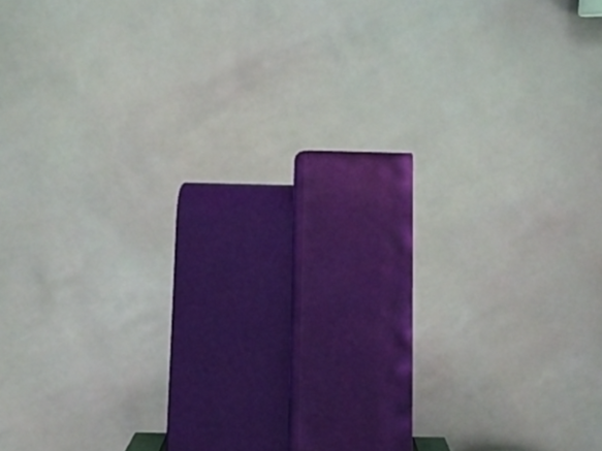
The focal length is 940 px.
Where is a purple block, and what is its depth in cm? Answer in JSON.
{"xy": [288, 447], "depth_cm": 14.0}
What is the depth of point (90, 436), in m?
0.31
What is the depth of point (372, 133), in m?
0.30
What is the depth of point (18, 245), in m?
0.29
